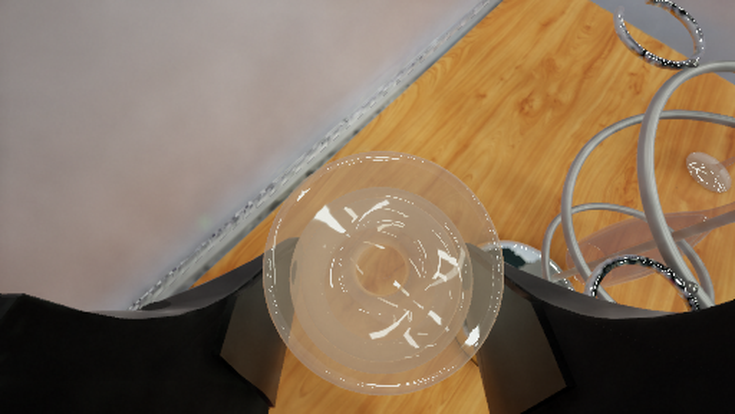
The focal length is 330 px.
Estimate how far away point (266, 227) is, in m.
0.36
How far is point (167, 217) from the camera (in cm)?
27.6
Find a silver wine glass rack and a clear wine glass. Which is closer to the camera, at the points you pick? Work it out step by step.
Silver wine glass rack: pixel (511, 252), depth ≈ 36.3 cm
Clear wine glass: pixel (422, 253), depth ≈ 7.8 cm
Comparison: 7.8 < 36.3
Closer to the camera: clear wine glass
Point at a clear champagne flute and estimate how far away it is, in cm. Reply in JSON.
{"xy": [704, 168], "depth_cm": 48.6}
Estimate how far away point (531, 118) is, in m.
0.49
